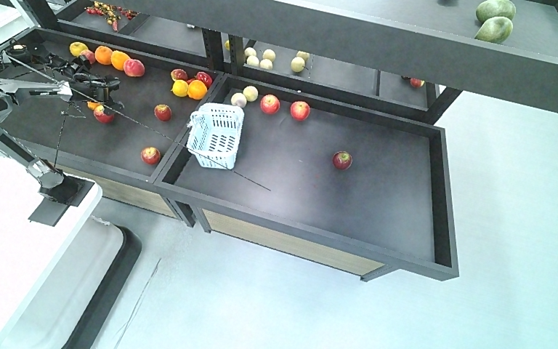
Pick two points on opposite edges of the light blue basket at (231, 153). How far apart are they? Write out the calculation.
Real size ≈ 28.9 cm
Opposite edges: (210, 167), (216, 103)
Apparent size = √((216 - 210)² + (167 - 103)²) = 64 px
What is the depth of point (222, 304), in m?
1.488
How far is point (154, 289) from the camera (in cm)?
150.3
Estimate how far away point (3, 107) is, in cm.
60.7
